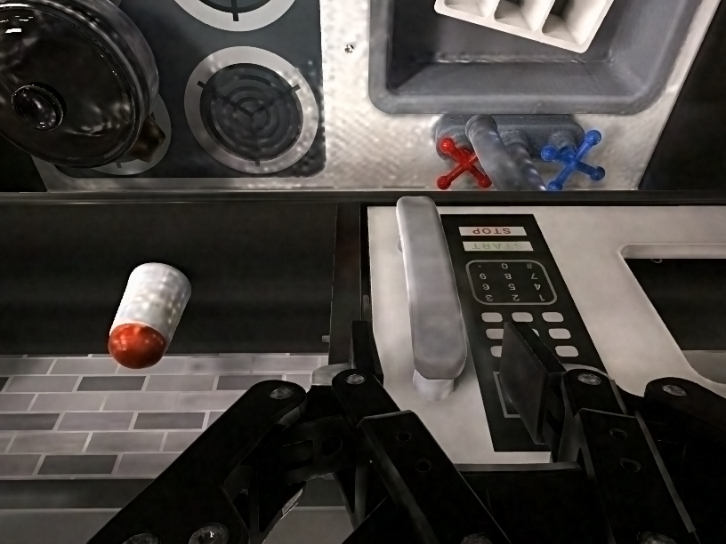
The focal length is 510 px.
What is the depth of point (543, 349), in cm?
14.4
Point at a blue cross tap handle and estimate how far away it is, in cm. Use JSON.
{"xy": [547, 152], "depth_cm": 41.0}
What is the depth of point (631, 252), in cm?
24.6
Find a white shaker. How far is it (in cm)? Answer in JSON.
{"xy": [156, 305], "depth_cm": 27.0}
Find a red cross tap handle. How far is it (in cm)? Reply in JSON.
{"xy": [459, 156], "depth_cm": 41.2}
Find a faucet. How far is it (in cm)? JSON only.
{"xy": [510, 168], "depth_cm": 31.1}
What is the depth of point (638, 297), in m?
0.216
